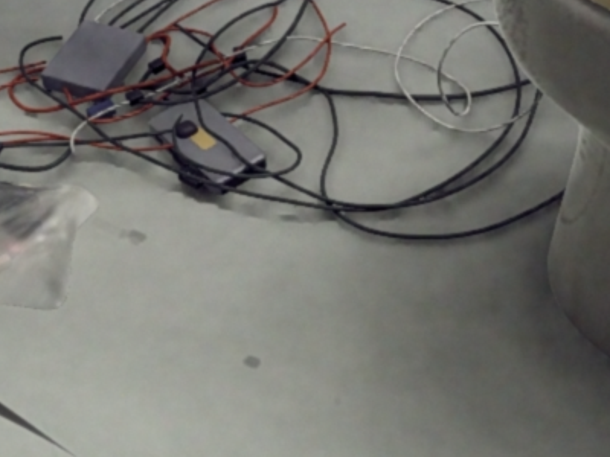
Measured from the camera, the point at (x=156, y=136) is 1.29 metres away.
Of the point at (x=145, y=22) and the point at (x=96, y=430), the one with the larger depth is the point at (x=145, y=22).
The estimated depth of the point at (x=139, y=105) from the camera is 1.34 metres.
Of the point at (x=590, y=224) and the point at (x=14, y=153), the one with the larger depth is the point at (x=14, y=153).
